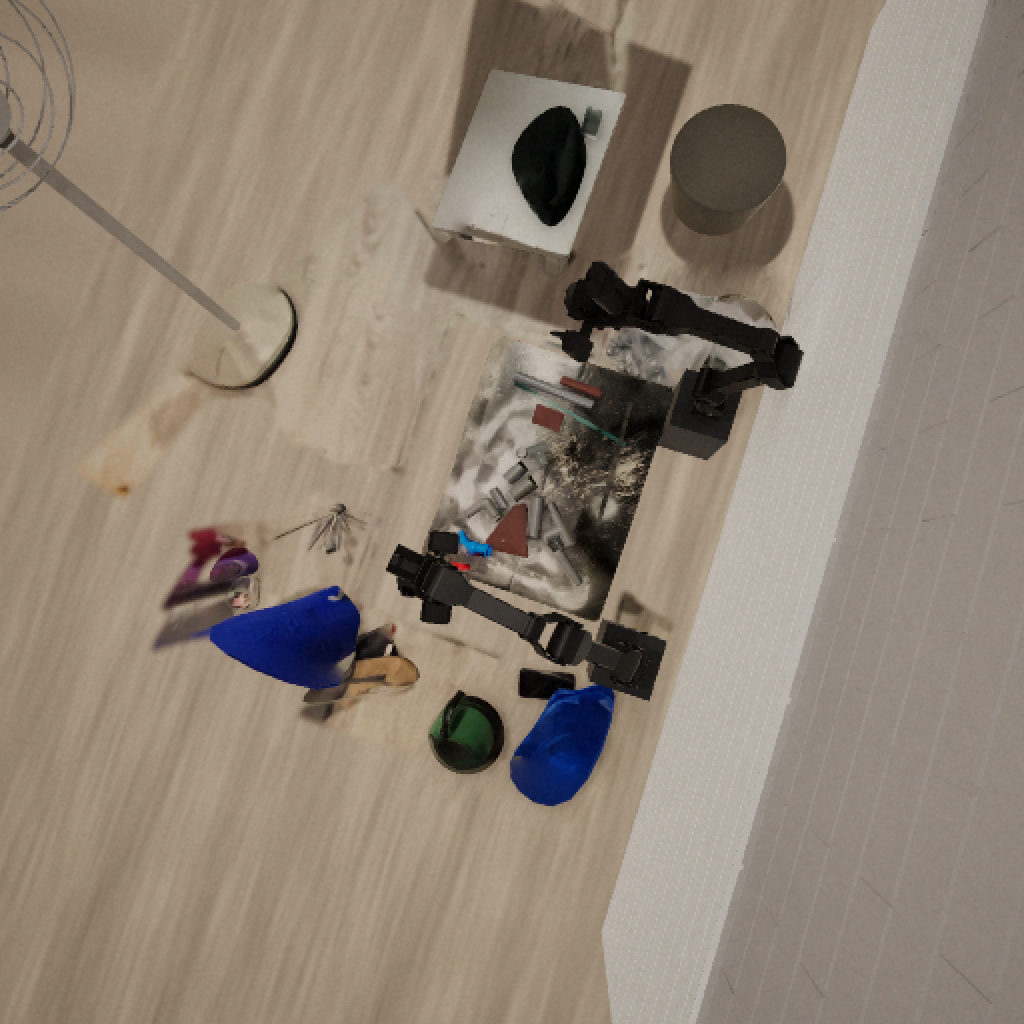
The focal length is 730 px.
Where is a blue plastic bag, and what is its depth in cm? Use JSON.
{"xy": [539, 759], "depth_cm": 182.5}
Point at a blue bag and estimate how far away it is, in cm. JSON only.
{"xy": [319, 651], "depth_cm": 187.0}
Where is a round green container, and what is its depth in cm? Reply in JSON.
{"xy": [481, 739], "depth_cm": 187.1}
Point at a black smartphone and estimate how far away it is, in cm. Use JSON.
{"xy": [555, 681], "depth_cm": 189.2}
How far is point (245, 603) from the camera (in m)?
1.97
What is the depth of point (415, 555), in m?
1.37
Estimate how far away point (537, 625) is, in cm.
126.5
